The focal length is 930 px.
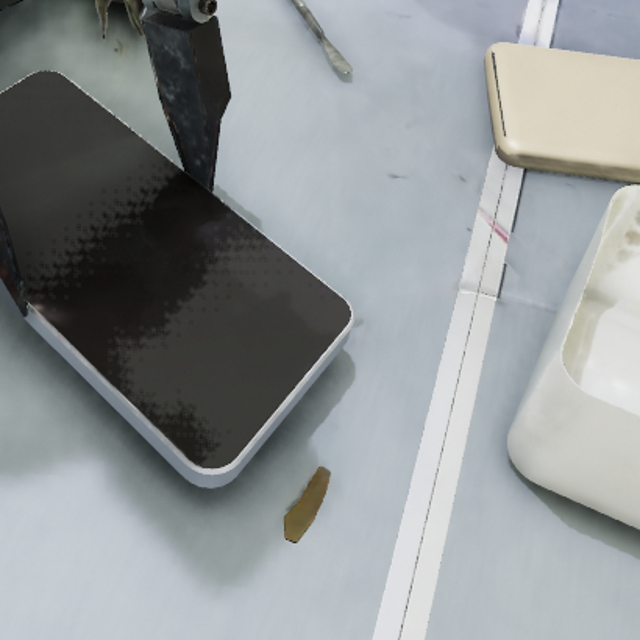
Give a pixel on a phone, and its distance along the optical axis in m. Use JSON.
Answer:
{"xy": [170, 348], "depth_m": 0.261}

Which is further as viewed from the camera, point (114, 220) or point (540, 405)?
point (114, 220)

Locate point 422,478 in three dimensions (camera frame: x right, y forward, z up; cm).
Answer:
(3.0, 27.4, -4.6)

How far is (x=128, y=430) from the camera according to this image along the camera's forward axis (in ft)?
0.879

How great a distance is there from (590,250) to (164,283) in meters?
0.130

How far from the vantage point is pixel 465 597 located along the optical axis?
0.836 ft

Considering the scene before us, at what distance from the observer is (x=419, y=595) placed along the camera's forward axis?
252 mm

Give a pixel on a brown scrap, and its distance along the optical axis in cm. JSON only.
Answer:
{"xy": [295, 522], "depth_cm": 25.9}

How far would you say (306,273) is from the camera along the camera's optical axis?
286mm

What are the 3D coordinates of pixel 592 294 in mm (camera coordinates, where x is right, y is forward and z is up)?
(93, 324, 9)

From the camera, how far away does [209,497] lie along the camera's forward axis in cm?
26.0

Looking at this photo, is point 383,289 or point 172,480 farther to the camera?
point 383,289

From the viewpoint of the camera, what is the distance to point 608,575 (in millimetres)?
266

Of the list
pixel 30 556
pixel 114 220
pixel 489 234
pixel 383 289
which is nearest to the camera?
pixel 30 556

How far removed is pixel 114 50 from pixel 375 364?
0.172 metres

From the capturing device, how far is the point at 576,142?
364mm

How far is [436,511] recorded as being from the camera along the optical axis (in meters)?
0.268

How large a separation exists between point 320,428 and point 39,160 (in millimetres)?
125
